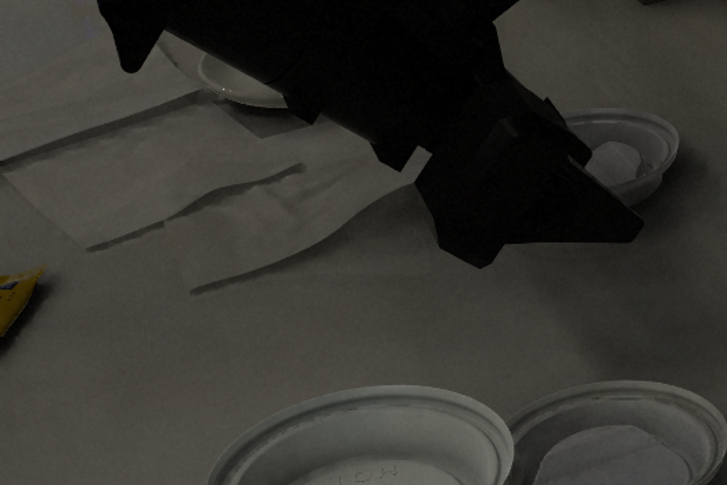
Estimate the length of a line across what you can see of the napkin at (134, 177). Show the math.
Real size: about 12.2 cm
Edges: (37, 209), (258, 138)
Size in the image = sqrt((258 - 37)^2 + (209 - 138)^2) = 232 px
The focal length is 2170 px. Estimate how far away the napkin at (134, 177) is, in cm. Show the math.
Depth = focal length * real size / size in the image = 2170 * 12.2 / 232 = 114.1 cm
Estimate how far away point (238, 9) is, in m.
0.798
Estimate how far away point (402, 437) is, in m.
0.671
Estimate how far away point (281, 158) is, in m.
1.107
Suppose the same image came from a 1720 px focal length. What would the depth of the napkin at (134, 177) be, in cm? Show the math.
Depth = focal length * real size / size in the image = 1720 * 12.2 / 232 = 90.4 cm
